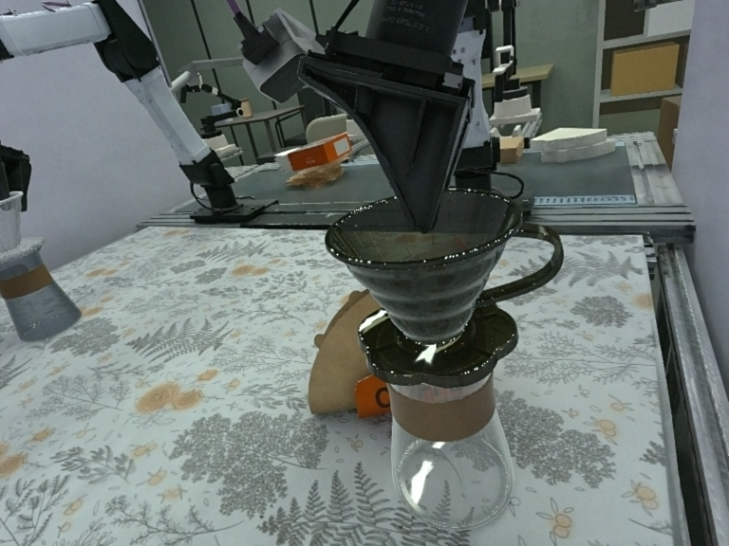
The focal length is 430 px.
From the camera, how far is the dark dripper at (448, 306) (cm)? Return JSON. -> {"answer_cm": 22.1}
how far is it point (710, 130) to the dark dripper at (448, 306)
Give it in cm. Return JSON. -> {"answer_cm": 56.7}
Could you estimate how far point (362, 541) is from the camera (cm)? Return JSON. -> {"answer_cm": 29.8}
Tell me: point (412, 78) or point (552, 166), which is nearer the camera? Return JSON. -> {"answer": "point (412, 78)"}
